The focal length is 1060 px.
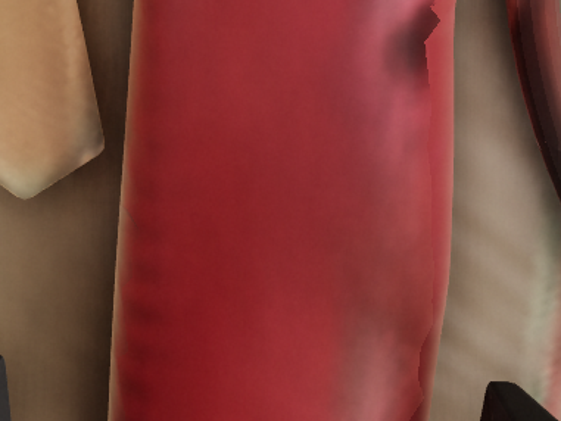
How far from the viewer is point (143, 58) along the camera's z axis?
0.097 m

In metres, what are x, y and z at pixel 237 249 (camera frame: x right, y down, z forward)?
(-0.004, 0.004, 0.098)

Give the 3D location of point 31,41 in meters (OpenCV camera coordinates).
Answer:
(-0.024, -0.017, 0.104)

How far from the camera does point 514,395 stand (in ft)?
0.355

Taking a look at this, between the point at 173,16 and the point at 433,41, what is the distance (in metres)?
0.023

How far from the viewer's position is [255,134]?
93 mm

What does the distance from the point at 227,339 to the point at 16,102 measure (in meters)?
0.031

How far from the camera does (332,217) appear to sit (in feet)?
0.314

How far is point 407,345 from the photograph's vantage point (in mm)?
103

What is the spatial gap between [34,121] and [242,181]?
0.025m

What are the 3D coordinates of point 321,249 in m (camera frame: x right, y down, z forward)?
(0.004, 0.004, 0.097)

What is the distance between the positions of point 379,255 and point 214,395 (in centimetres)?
2.2

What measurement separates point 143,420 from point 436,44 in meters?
0.048

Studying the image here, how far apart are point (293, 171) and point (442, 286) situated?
2.2cm

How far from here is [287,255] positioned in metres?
0.097

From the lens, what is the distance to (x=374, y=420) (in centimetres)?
10.5

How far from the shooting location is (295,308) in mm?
99

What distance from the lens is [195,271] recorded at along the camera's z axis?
100 millimetres
